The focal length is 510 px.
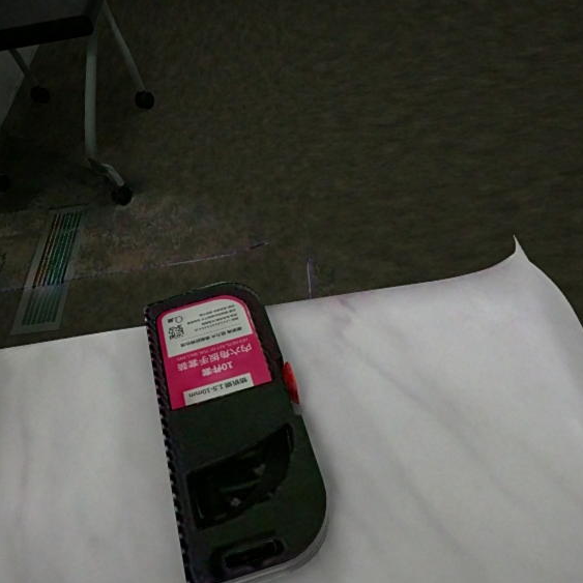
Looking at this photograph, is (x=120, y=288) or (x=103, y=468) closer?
(x=103, y=468)

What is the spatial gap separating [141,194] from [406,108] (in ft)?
3.16

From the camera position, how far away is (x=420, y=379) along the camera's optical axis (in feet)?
1.27

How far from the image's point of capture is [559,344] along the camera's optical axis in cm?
39.6

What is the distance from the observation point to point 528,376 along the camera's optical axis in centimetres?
37.9

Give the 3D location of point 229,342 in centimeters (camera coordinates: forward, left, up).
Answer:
(37.9, 4.7, -3.8)

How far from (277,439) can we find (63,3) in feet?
5.67

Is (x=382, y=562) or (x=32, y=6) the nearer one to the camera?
(x=382, y=562)

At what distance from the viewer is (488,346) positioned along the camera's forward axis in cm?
39.8

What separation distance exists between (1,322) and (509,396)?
4.676 feet

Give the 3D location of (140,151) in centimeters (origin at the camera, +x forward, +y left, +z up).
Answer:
(183.2, 55.2, 50.9)

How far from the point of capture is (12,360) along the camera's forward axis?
1.422 feet

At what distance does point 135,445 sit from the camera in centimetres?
37.4

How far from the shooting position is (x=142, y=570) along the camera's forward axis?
32.1 cm

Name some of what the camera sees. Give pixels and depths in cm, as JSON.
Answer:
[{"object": "black box", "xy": [245, 538], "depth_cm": 29.4}]

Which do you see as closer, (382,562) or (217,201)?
(382,562)

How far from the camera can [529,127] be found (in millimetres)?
1673

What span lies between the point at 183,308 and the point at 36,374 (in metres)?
0.14
